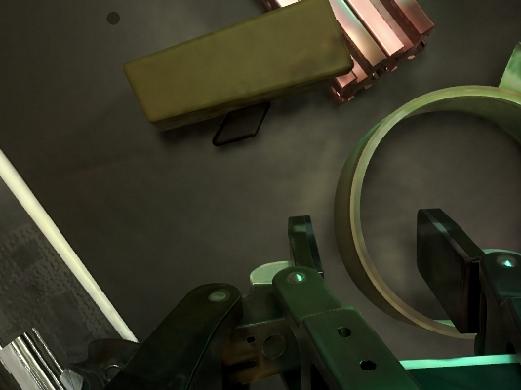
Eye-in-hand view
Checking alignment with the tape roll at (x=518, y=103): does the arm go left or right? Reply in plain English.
Horizontally, the tape roll is offset from the gripper to the right.
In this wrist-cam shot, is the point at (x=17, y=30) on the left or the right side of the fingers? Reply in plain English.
Aligning the TCP with the point at (x=17, y=30) requires a shift to the left.
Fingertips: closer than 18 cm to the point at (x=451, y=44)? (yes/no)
yes
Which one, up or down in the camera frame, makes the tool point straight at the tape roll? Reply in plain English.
In the camera picture, the vertical way to aim at the tape roll is up.
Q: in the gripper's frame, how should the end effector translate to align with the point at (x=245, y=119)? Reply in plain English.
In the plane at right angles to the fingers, the tool must move to align with the point at (x=245, y=119) by 3.7 cm left and 3.3 cm up.
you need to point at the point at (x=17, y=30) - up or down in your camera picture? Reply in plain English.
For pointing at the point at (x=17, y=30), the required shift in the wrist image is up.
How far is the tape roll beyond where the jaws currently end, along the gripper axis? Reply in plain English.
Moving straight along its axis, the tool tip reaches the level of the tape roll after 1.6 cm.
